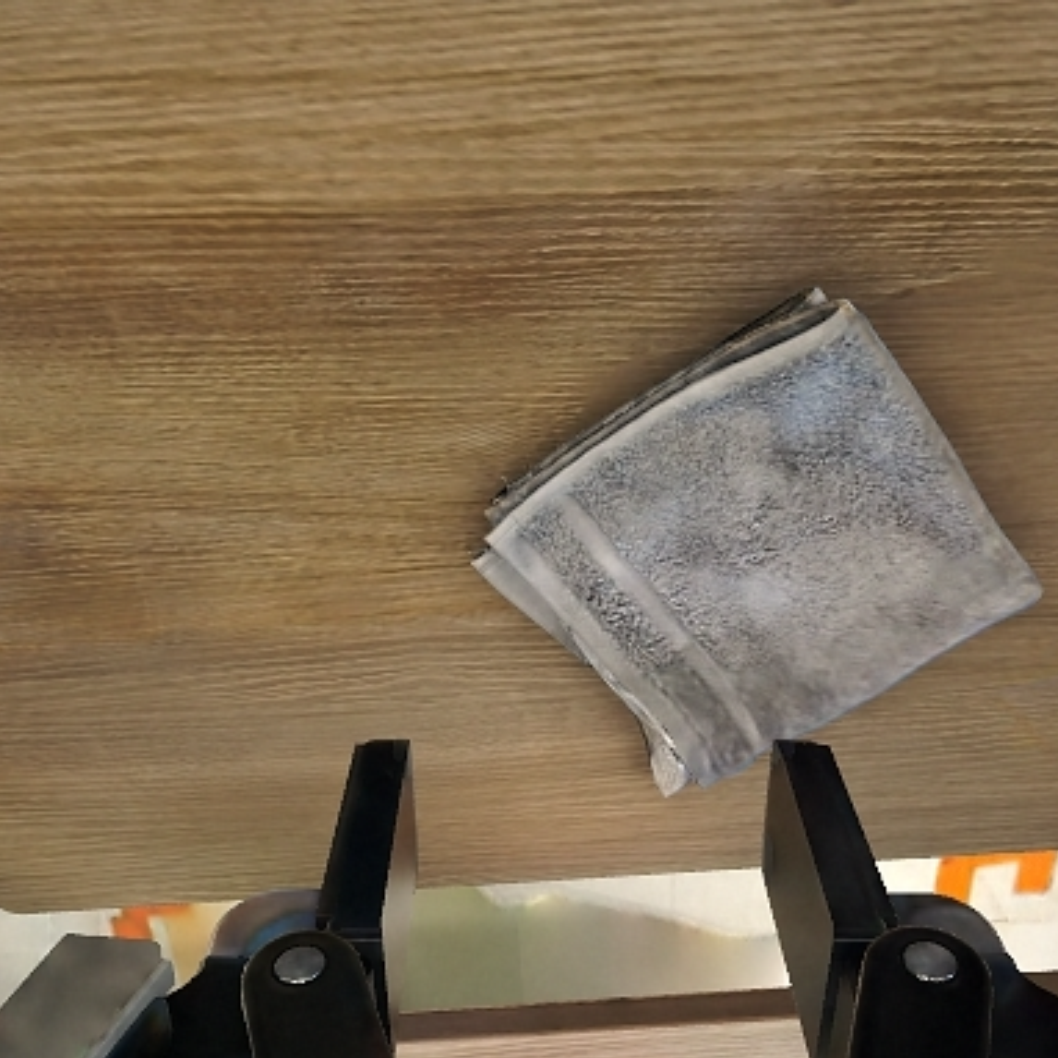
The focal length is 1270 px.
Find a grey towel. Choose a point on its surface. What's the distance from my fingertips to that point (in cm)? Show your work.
Where the fingertips would meet: pixel (587, 790), depth ≈ 17.3 cm
Grey towel: pixel (702, 519), depth ≈ 49.2 cm
Forward = object depth − fingertip depth = 49.2 − 17.3 = 31.9 cm
Right of the fingertips ≈ 6.1 cm
Down from the fingertips ≈ -5.7 cm
Distance = √(forward² + right² + down²) = √(31.9² + 6.1² + (-5.7)²) = 33.0 cm
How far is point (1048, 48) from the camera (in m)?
0.424
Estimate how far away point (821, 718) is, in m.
0.547
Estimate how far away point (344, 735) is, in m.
0.577
